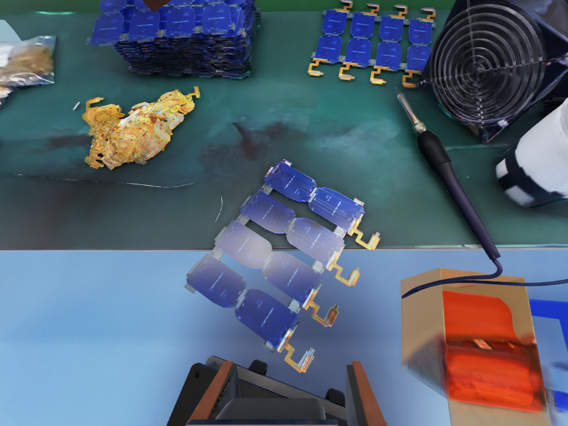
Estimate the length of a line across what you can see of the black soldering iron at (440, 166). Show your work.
True size ≈ 20.6 cm
Opposite edges: (402, 93), (488, 258)
Apparent size = √((488 - 402)² + (258 - 93)²) = 186 px
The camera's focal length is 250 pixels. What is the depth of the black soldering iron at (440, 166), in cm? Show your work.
Distance from the camera = focal length · true size / apparent size = 250 · 20.6 / 186 = 27.7 cm
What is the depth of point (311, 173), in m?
0.287
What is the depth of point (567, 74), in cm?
22.8
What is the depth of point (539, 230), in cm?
26.0
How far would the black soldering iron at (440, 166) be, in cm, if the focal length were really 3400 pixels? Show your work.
Distance from the camera = focal length · true size / apparent size = 3400 · 20.6 / 186 = 376.6 cm
